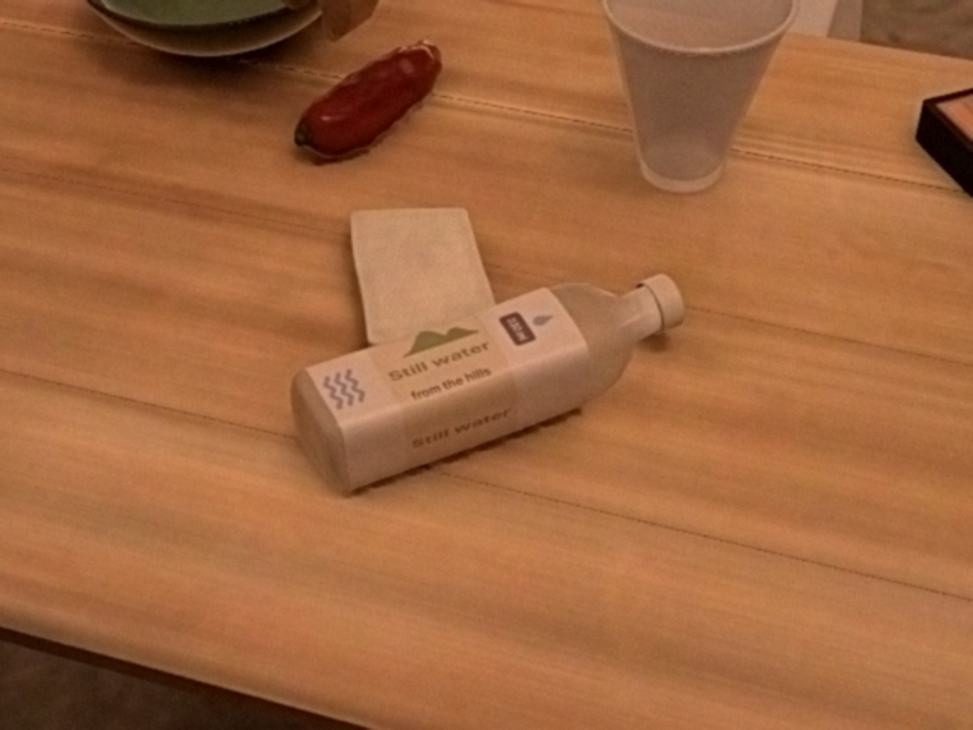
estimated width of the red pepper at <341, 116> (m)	0.043
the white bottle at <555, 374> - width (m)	0.064
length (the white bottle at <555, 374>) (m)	0.201
